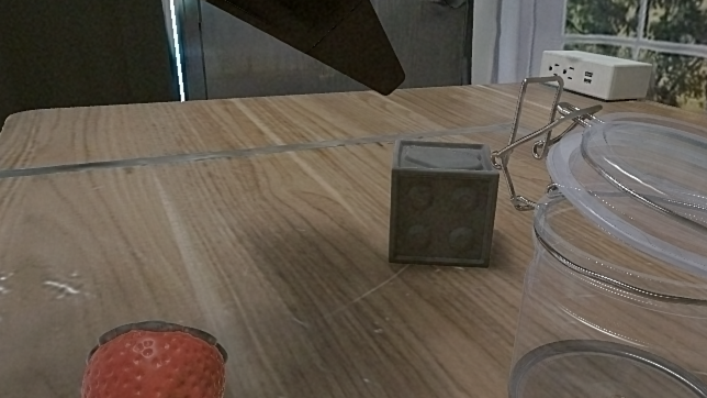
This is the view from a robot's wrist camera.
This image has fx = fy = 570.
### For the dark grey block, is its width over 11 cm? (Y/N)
N.

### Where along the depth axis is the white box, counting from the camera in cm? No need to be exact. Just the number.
78

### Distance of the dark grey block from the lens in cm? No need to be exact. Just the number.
30

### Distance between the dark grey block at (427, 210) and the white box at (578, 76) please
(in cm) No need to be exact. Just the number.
56

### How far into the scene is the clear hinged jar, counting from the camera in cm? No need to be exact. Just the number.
15

